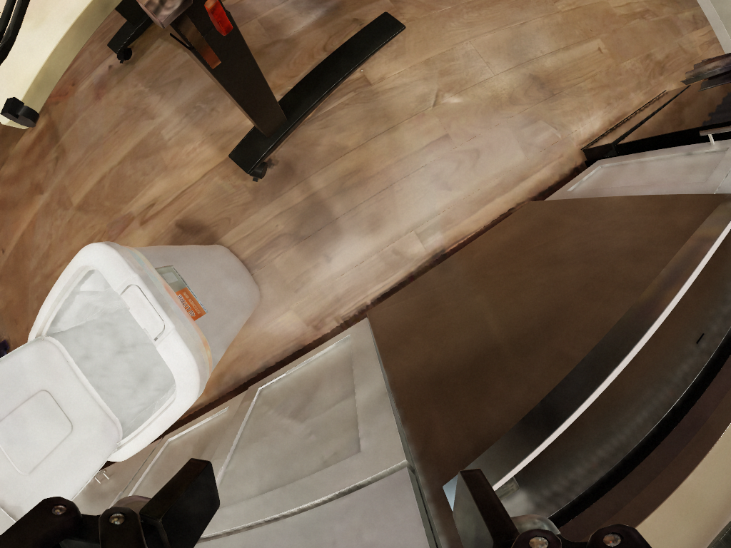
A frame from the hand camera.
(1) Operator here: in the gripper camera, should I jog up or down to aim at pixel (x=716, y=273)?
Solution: up
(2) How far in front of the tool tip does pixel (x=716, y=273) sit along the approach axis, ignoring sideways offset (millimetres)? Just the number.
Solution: 112
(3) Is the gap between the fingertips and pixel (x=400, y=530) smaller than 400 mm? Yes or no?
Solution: Yes.
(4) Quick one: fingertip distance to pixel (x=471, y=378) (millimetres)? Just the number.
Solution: 325
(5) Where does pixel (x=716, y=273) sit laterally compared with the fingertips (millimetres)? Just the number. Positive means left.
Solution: -400
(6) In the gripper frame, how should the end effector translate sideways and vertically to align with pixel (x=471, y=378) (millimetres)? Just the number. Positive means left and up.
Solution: [-146, -51]
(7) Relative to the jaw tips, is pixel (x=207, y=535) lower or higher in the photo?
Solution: Lower.
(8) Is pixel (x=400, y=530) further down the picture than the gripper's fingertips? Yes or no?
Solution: Yes.
